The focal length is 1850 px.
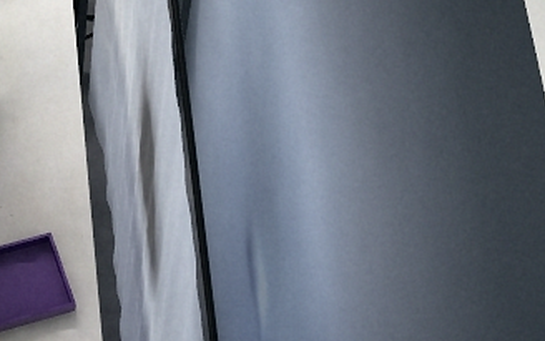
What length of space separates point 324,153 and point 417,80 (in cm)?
75.9

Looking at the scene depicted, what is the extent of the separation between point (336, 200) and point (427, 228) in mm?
681

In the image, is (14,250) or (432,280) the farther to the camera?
(14,250)

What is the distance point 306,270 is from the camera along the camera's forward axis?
383.4 cm

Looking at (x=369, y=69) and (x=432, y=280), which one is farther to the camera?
(x=369, y=69)

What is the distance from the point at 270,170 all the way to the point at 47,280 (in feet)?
2.187

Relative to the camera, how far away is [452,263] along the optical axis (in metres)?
2.693

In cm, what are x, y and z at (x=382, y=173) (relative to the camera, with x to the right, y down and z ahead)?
(18.5, 0.6, 310.5)

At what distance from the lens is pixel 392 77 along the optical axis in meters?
3.001

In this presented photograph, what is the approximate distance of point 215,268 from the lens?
5.210 meters

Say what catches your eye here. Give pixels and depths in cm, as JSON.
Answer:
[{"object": "box", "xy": [9, 300], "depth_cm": 446.4}]

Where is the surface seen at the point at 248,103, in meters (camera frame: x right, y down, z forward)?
(-0.058, -0.161, 4.480)

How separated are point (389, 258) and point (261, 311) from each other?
1.380 m

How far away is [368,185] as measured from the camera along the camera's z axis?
3222 mm

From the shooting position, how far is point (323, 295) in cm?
367.1

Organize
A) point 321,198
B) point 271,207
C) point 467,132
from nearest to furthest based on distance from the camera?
point 467,132 → point 321,198 → point 271,207

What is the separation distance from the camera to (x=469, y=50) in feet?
8.375

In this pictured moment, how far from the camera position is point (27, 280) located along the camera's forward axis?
4495 mm
